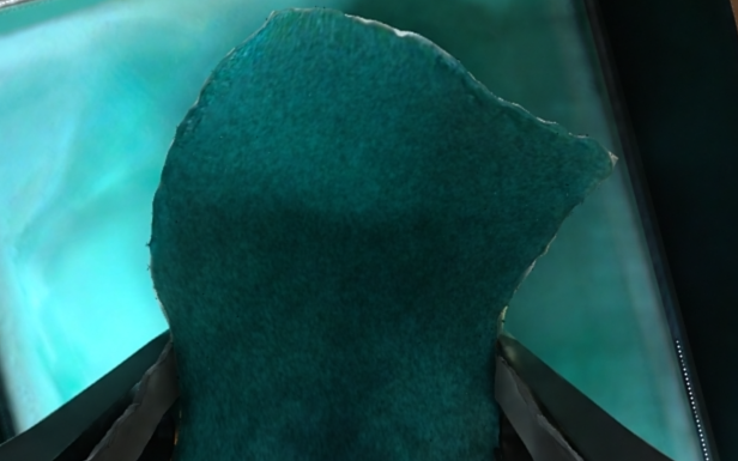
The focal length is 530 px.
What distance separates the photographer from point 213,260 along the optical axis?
0.081 meters

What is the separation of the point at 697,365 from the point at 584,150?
8.5cm

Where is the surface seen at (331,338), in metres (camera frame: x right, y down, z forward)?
(-0.006, 0.017, 0.081)

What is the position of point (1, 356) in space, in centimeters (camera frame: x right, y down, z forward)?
(-9.2, 3.2, 12.8)

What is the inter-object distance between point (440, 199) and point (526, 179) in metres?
0.013

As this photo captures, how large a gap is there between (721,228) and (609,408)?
52mm

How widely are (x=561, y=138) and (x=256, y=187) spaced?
0.047m

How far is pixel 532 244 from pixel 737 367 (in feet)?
0.254

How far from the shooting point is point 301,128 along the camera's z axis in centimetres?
8.1

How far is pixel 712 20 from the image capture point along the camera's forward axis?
109 millimetres

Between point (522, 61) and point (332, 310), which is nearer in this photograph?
point (332, 310)

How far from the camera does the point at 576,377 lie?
13.7 cm

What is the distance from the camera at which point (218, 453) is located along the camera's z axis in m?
0.081

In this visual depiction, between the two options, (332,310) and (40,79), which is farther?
(40,79)

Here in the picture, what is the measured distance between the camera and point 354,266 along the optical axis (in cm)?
8.1

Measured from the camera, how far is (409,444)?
0.082 m

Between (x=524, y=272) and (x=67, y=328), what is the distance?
0.361 feet

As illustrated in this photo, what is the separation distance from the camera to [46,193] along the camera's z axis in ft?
0.426

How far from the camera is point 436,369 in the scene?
8.2cm

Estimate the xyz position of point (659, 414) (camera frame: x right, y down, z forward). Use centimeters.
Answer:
(7.4, 4.7, 13.8)

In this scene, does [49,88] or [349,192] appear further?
[49,88]
